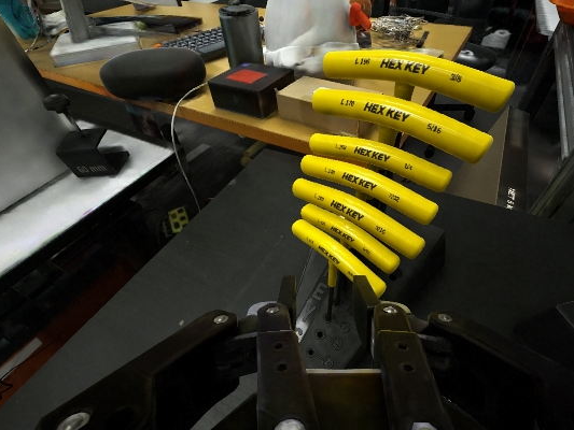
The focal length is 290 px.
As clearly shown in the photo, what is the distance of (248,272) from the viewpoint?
0.336m

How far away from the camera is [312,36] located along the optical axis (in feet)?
1.612

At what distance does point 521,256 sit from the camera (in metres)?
0.314

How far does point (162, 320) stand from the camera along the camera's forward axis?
1.005 ft

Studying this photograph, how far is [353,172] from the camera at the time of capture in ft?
0.652

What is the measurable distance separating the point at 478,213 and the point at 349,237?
0.270 m

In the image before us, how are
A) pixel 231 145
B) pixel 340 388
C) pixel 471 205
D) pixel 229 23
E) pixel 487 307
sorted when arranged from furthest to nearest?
pixel 231 145
pixel 229 23
pixel 471 205
pixel 487 307
pixel 340 388

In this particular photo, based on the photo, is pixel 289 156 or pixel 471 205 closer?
pixel 471 205

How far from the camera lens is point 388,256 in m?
0.180

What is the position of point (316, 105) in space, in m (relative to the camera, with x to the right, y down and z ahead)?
(0.023, -0.086, 0.229)

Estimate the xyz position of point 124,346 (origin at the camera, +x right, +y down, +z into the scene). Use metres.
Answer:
(-0.155, 0.126, 0.292)

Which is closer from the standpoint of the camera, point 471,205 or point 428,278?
point 428,278

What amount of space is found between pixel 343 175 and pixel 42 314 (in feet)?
4.736

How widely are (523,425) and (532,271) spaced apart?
0.297 m

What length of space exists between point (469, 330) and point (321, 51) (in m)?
0.523

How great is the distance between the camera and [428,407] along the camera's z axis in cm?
5.9

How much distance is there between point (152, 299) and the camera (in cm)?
32.5
